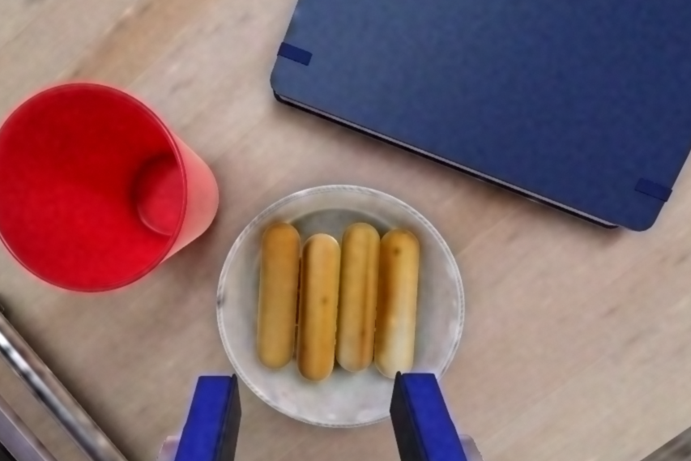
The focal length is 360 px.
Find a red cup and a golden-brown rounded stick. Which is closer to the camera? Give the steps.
Red cup: at (136, 192), depth ≈ 21.2 cm
Golden-brown rounded stick: at (347, 344), depth ≈ 17.1 cm
Depths: 17.1 < 21.2
Closer: golden-brown rounded stick
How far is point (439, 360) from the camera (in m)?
0.166
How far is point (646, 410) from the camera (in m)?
0.209
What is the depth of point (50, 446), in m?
0.230
